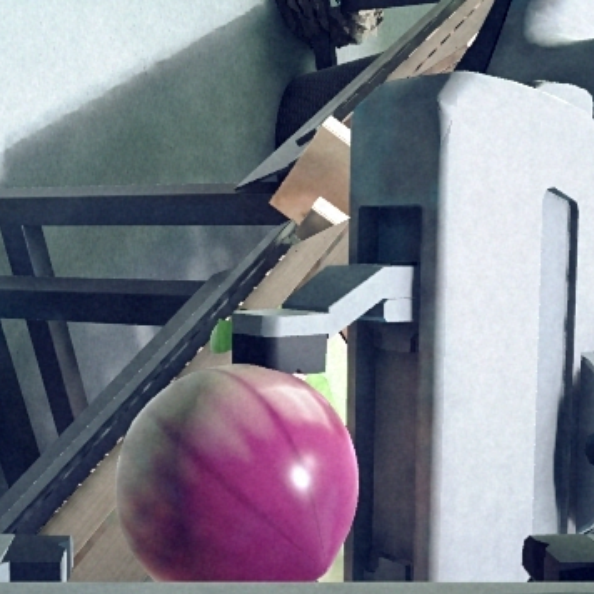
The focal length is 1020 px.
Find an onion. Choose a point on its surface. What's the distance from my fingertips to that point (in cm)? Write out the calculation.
Where the fingertips would meet: pixel (296, 574), depth ~ 17.9 cm
Onion: pixel (197, 508), depth ~ 21.3 cm
Forward = object depth - fingertip depth = 21.3 - 17.9 = 3.4 cm
Right of the fingertips ~ -1.7 cm
Down from the fingertips ~ -0.6 cm
Total distance = sqrt(forward**2 + right**2 + down**2) = sqrt(3.4**2 + (-1.7)**2 + (-0.6)**2) = 3.8 cm
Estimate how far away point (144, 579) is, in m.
0.366
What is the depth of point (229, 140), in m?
1.553
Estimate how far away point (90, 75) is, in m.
1.212
